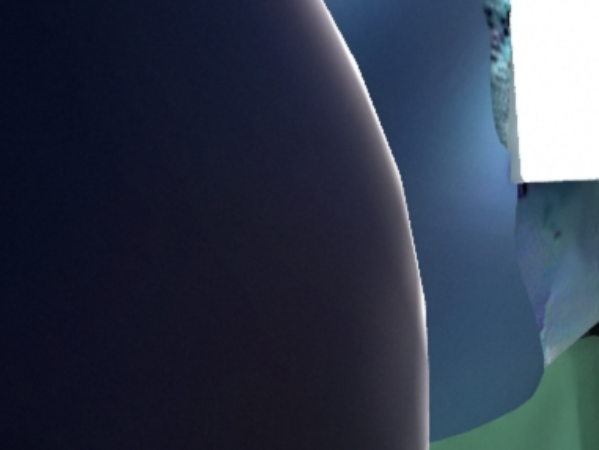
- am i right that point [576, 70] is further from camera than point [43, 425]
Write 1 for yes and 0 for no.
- 1
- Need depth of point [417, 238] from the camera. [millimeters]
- The camera is 517 mm from point [417, 238].
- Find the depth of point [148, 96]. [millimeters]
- 125 mm from the camera.
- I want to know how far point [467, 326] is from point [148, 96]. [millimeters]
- Around 461 mm, point to point.
